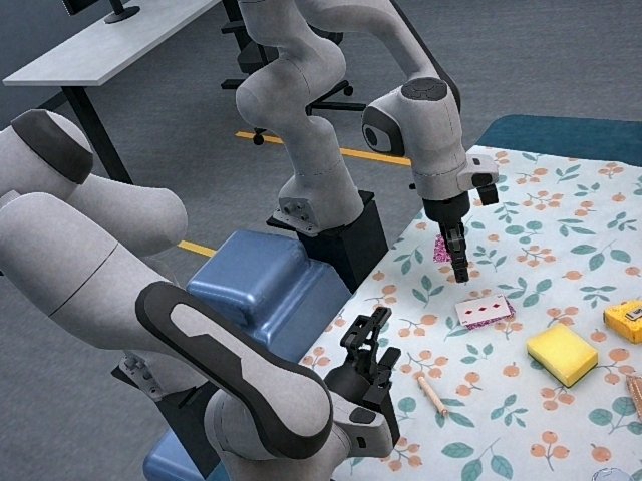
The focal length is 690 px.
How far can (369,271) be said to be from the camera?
1.636m

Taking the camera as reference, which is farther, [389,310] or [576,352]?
[576,352]

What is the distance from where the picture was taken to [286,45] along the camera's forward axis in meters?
1.324

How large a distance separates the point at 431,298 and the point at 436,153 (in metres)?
0.345

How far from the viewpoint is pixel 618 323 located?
3.571 feet

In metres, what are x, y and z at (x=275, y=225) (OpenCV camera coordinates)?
(-0.108, -0.034, 1.624)

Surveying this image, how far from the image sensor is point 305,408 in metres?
0.735

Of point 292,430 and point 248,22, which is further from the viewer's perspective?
point 248,22

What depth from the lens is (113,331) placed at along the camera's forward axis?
0.722m

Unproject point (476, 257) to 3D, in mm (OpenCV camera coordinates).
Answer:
(304, 32, 1345)

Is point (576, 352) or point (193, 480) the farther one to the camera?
point (193, 480)

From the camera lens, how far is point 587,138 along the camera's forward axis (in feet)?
5.113

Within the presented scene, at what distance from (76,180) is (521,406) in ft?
2.347

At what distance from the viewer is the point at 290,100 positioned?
135.2 cm

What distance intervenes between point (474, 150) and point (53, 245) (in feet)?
3.802

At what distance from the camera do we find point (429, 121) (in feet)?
3.326

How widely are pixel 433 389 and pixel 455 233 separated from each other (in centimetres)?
25.5
